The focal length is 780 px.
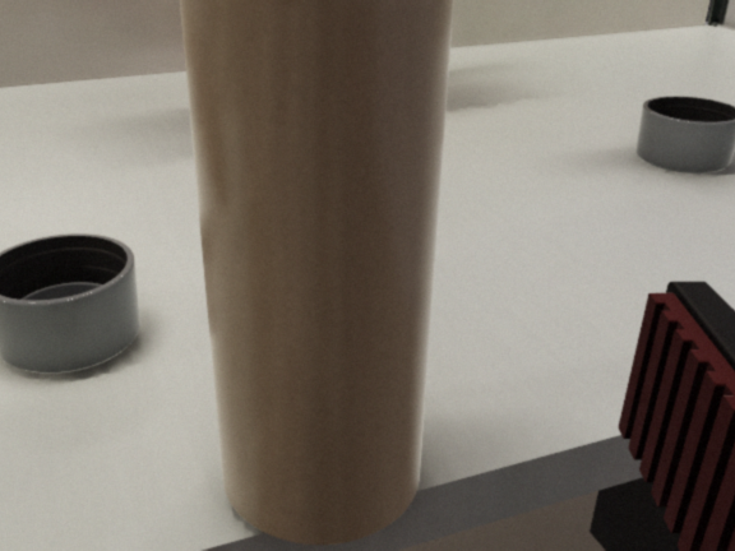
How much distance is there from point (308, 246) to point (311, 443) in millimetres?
52

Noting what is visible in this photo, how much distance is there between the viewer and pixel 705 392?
84 mm

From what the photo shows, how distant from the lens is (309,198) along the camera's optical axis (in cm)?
15.4

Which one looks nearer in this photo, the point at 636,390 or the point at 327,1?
the point at 636,390

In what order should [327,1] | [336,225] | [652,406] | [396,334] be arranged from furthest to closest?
[396,334], [336,225], [327,1], [652,406]

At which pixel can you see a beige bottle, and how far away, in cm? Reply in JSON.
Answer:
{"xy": [310, 297], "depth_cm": 16.5}

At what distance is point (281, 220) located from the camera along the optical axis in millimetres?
157

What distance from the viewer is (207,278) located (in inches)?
7.15

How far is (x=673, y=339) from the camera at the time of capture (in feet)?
0.299

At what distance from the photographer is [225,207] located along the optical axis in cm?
16.3

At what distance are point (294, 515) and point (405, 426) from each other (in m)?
0.036

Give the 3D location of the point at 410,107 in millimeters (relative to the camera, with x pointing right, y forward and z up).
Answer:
(8, 153, 33)

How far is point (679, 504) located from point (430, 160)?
9.4cm

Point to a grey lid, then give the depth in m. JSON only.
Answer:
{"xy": [66, 300], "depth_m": 0.252}

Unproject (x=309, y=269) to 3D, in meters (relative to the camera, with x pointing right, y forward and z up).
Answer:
(-0.012, 0.162, 0.001)

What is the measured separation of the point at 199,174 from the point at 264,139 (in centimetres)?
2.5

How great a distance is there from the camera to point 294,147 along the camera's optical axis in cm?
14.9

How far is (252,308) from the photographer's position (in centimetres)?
17.1

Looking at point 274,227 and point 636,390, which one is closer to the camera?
point 636,390
